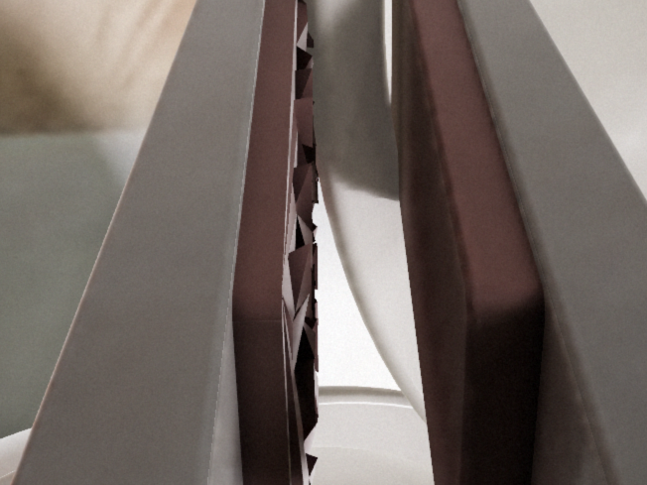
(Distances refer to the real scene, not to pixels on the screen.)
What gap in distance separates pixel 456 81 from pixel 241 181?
0.053ft

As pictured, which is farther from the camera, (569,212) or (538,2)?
(538,2)

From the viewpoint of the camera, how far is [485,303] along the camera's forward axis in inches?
1.82

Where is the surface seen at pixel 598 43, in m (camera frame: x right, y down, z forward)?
(0.036, -0.026, 0.154)

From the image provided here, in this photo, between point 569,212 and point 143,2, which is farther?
point 143,2

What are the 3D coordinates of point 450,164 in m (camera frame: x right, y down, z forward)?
(0.006, -0.004, 0.056)

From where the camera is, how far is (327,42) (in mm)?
81

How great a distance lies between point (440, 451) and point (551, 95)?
1.9 cm

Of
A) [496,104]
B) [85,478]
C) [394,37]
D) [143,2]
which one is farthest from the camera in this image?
[143,2]

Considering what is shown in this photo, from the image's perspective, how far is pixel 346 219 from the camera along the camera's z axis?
8.7 cm

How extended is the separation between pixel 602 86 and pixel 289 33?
0.094 metres

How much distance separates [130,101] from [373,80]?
0.209 feet

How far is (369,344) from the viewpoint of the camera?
187 millimetres

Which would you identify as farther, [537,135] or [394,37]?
[394,37]

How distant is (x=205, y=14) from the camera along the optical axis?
0.235 ft

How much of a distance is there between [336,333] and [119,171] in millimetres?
50

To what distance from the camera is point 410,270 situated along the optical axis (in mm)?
80

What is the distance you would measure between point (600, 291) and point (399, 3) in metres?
0.045

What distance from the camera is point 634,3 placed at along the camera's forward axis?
155 millimetres

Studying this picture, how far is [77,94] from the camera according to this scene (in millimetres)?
139

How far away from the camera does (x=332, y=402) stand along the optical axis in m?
0.116

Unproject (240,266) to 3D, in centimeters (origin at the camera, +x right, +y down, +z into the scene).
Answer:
(-0.3, 0.1, 4.8)

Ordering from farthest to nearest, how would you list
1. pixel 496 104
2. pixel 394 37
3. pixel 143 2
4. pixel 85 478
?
pixel 143 2, pixel 394 37, pixel 496 104, pixel 85 478
